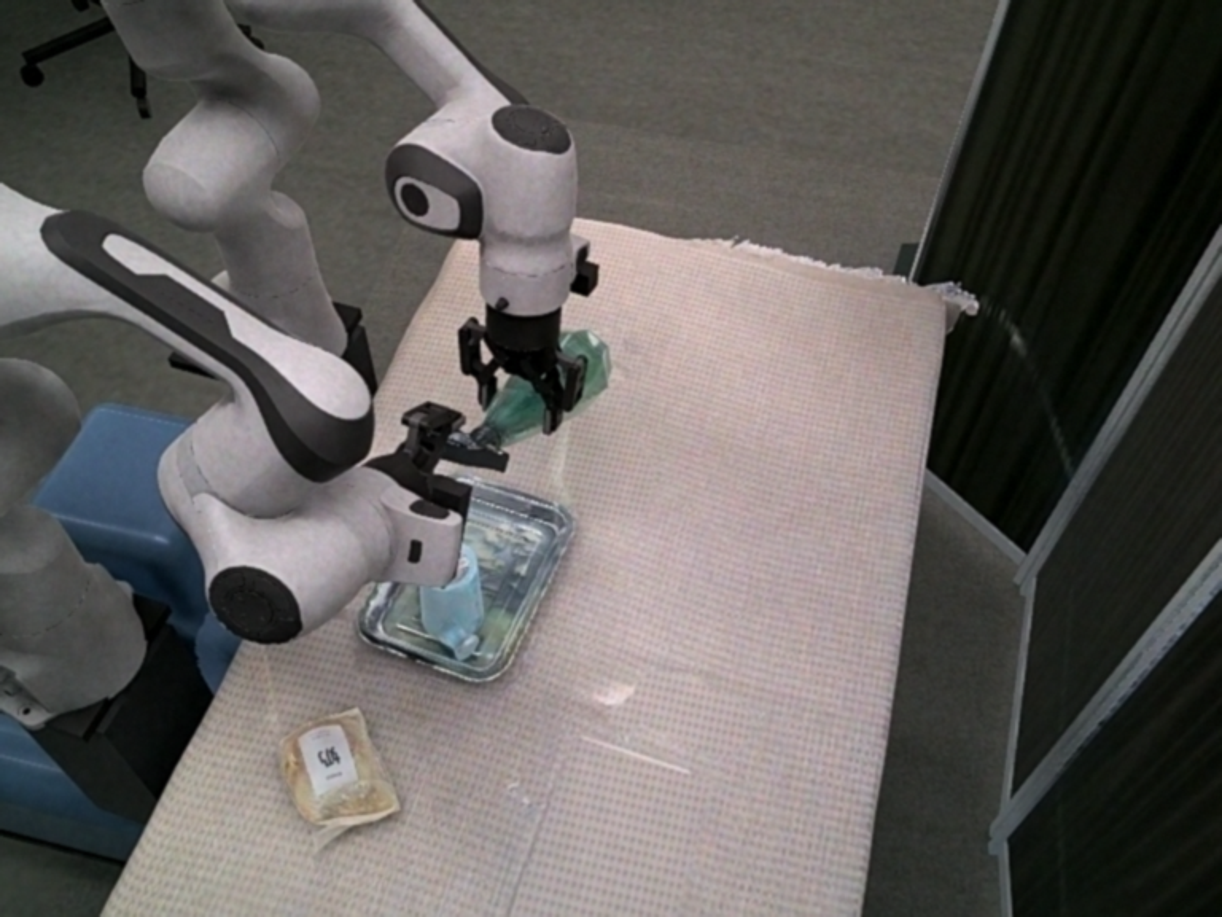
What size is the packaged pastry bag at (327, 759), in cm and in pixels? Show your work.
True span ≈ 11.8 cm
Opposite edges: (310, 721), (357, 824)
Span in pixels = √((357 - 310)² + (824 - 721)²) = 113 px
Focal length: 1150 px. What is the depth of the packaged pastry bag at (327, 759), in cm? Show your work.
Distance from the camera = focal length × true span / span in pixels = 1150 × 11.8 / 113 = 120.1 cm
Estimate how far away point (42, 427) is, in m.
1.03
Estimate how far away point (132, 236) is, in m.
0.79
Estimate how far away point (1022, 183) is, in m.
1.75
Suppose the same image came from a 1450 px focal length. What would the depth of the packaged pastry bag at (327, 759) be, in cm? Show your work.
Distance from the camera = focal length × true span / span in pixels = 1450 × 11.8 / 113 = 151.4 cm
